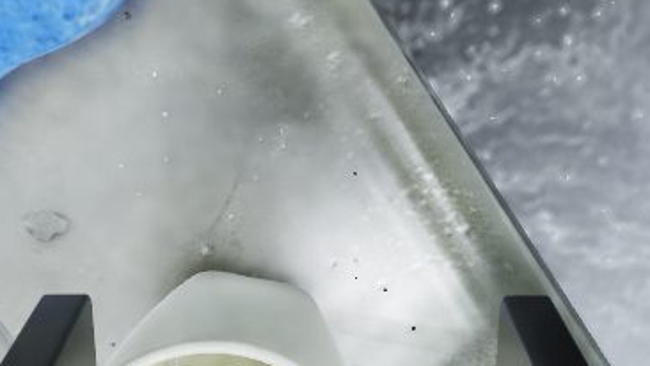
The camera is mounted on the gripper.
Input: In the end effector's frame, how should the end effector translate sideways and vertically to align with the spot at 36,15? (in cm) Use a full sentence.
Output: Move the gripper 9.5 centimetres to the left and 2.4 centimetres up.
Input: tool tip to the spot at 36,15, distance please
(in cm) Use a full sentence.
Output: The gap from the gripper tips to the spot at 36,15 is around 21.9 centimetres.
